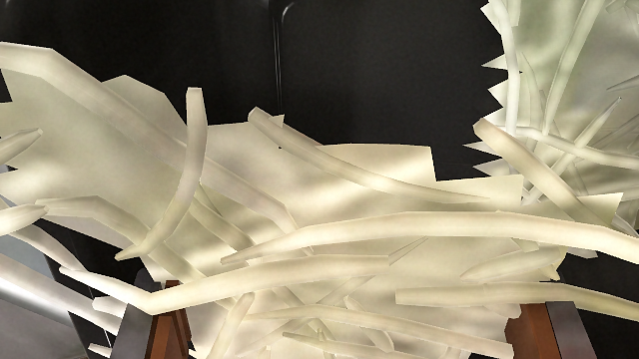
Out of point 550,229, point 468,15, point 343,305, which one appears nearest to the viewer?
point 550,229

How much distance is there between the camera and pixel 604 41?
0.146 metres

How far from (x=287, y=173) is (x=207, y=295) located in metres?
0.023

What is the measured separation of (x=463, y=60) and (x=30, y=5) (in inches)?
3.70

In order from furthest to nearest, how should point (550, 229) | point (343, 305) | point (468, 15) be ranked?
point (468, 15)
point (343, 305)
point (550, 229)

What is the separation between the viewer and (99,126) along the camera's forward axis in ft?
0.291

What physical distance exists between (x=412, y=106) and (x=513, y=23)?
0.033 m

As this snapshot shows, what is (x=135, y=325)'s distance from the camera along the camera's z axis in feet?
0.342

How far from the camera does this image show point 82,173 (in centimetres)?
9.4

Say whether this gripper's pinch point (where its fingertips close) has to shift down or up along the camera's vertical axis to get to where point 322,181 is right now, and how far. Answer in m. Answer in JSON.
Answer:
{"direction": "up", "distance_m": 0.020}

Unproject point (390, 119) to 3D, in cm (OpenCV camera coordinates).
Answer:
(1.8, -1.5, 17.0)

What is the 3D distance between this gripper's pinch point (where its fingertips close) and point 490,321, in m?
0.025

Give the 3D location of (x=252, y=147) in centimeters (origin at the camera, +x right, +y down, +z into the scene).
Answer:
(-0.9, -0.4, 9.1)

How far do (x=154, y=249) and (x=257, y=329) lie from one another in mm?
30

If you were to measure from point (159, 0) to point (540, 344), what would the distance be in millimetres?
95

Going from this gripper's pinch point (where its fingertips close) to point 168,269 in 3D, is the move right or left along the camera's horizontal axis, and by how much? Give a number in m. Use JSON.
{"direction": "left", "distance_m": 0.027}

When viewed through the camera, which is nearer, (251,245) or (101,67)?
(251,245)

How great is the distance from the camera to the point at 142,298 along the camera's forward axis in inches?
4.14

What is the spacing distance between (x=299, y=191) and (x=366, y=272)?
0.049 ft

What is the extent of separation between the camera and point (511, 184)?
0.095m

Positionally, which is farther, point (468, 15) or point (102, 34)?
point (468, 15)

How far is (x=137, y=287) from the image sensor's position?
107 mm

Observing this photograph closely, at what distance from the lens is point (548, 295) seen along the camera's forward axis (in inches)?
4.20

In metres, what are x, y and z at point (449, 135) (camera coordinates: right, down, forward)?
(0.033, -0.011, 0.171)

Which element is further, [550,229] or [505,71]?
[505,71]

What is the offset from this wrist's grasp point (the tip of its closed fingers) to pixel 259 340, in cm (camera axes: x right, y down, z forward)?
(-1.6, 0.8, 0.5)

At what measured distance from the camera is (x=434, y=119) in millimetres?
168
